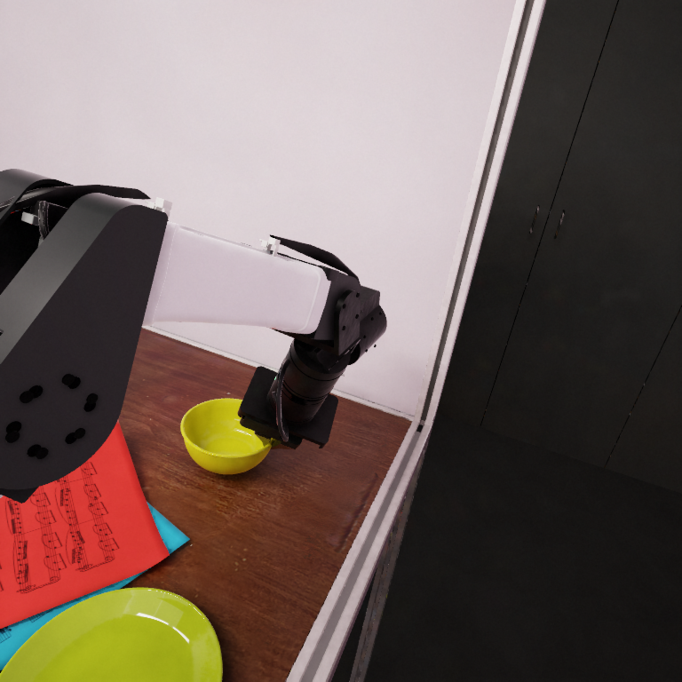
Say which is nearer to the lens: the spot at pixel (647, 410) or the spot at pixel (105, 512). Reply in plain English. The closer one is the spot at pixel (105, 512).
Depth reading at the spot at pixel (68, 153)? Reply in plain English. I'd estimate 838 mm.
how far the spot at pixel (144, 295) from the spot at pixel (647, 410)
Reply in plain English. Just about 2138 mm.
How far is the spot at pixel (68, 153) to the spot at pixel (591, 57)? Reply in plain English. Around 1622 mm.
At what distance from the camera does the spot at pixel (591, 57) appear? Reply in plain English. Roughly 1555 mm from the viewpoint.
